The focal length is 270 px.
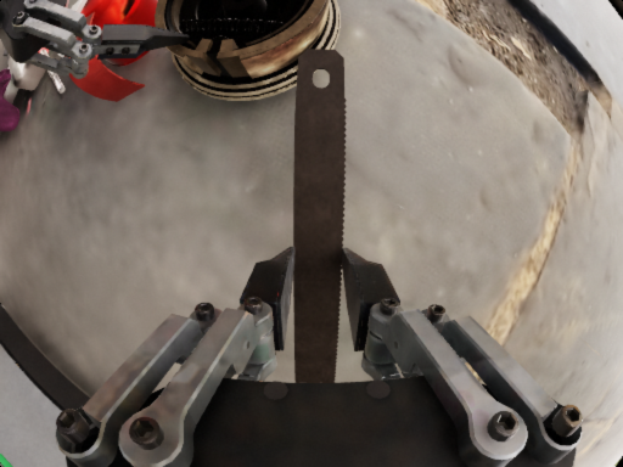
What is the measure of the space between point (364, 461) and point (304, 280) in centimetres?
10.8

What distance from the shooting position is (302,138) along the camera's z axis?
123 mm

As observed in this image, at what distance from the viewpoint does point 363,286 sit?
8.5 centimetres

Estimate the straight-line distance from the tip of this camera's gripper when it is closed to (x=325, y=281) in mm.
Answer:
16

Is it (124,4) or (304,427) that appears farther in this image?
(124,4)

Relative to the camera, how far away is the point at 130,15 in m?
0.14

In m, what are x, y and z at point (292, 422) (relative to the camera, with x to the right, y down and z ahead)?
(-0.003, 0.032, 0.037)

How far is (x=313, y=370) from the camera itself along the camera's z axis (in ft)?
0.48

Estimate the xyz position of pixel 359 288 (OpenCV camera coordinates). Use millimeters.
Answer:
(15, 18, 84)

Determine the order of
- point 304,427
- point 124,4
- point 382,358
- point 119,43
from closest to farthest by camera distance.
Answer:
point 304,427
point 382,358
point 119,43
point 124,4

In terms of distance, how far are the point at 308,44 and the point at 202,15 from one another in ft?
0.36

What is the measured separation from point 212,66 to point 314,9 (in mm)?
79

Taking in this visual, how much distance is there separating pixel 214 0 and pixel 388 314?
0.27 m

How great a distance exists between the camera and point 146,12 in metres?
0.15

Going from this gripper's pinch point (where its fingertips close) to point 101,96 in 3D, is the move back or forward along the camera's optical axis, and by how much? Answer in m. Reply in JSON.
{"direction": "forward", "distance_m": 0.027}

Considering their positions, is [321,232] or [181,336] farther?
[321,232]

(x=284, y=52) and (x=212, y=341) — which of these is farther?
(x=284, y=52)

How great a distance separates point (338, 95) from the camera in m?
0.12

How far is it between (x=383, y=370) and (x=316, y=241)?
2.97 inches

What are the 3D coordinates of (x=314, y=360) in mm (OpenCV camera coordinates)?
(2, 75, 146)

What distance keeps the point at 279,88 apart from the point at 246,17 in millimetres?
63

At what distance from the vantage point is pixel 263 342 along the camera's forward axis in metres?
0.07

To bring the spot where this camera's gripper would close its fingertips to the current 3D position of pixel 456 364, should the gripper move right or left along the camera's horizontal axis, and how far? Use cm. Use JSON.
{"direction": "right", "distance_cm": 2.4}

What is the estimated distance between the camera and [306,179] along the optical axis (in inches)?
4.99

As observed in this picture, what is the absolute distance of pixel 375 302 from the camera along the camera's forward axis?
0.08 m

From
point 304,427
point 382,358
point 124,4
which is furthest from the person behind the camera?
point 124,4

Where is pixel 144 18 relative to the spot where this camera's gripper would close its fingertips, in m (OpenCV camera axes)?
(-0.155, -0.204, 0.017)
